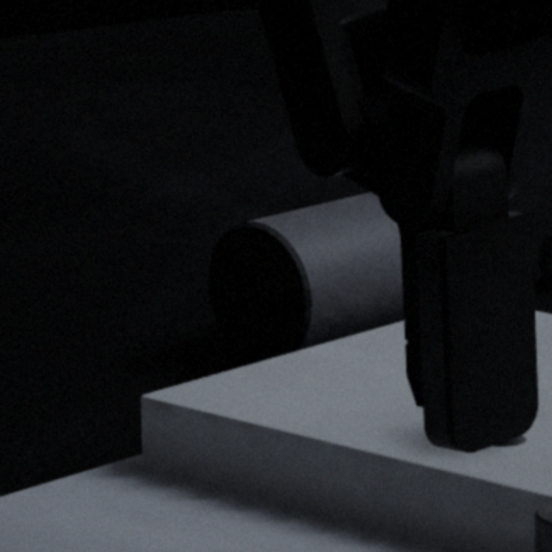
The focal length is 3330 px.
What's the depth of pixel (46, 77) in this frame? Answer: 44.5 inches
What distance is pixel (311, 293) from the camera at? Answer: 29.3 inches
which is nearer, pixel (391, 348) or pixel (450, 321) Answer: Pixel (450, 321)
Depth reading at pixel (67, 387)? Answer: 29.2 inches
Check whether the distance from the camera to pixel (408, 432) exceeds 53 inches. Answer: No
Along the viewing direction, how far away is pixel (322, 534)? Answer: 24.2 inches
Distance from pixel (391, 348) to pixel (450, 321)? Answer: 5.6 inches
